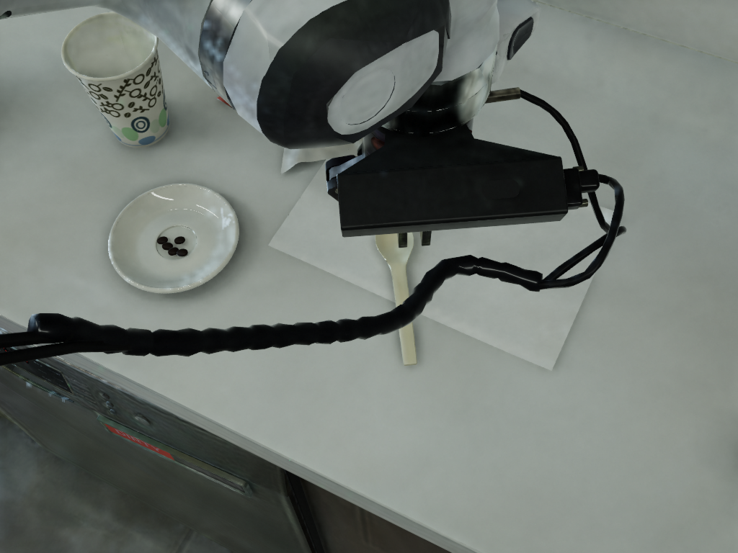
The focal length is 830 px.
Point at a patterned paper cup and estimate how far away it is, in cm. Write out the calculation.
Pixel: (91, 50)
Edge pixels: (87, 18), (167, 130)
Span in the image = √((167 - 87)² + (130 - 18)²) = 138 px
Physical span ≈ 12.8 cm
Distance from the camera = focal length · physical span / span in the image = 830 · 12.8 / 138 = 77.0 cm
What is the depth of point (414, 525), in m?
0.65
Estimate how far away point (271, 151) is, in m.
0.83
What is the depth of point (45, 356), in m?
0.29
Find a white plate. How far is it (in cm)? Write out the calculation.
Pixel: (154, 219)
Edge pixels: (114, 267), (232, 208)
Span in the image = √((232 - 114)² + (267 - 208)²) = 132 px
Physical span ≈ 12.0 cm
Distance from the camera = focal length · physical span / span in the image = 830 · 12.0 / 132 = 75.5 cm
